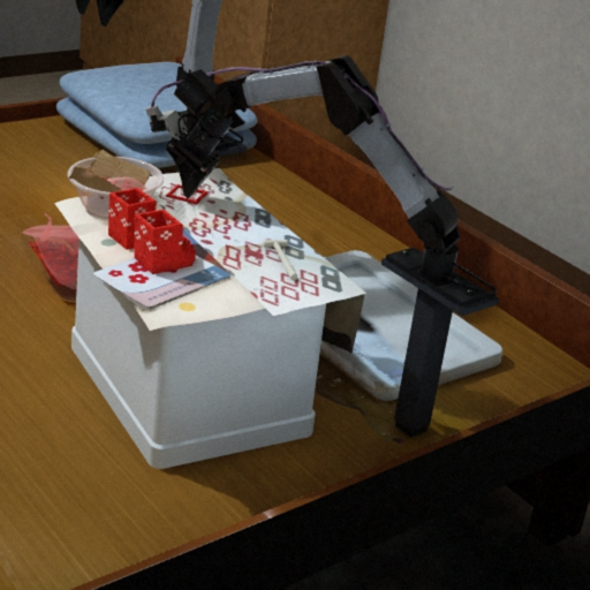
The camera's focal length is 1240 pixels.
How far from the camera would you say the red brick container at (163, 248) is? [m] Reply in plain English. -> In this image, the depth of the red brick container at (163, 248) is roughly 2.26 meters.
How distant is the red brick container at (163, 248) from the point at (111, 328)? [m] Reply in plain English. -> From the point at (111, 328) to the red brick container at (163, 248) it is 0.25 meters.
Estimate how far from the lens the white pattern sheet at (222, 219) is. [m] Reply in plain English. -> In this image, the depth of the white pattern sheet at (222, 219) is roughly 2.52 meters.
